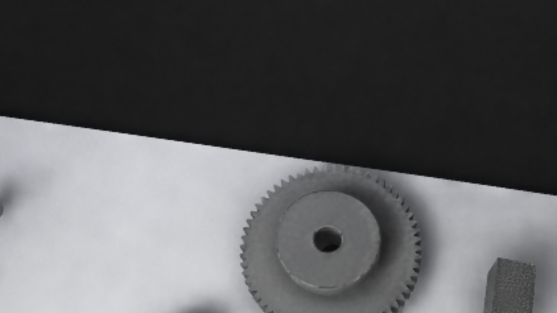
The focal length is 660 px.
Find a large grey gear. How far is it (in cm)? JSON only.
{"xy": [318, 287], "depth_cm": 21.3}
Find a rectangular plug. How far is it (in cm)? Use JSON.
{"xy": [506, 305], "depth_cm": 20.4}
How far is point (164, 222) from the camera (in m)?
0.244
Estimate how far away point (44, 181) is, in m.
0.250
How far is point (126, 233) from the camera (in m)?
0.243
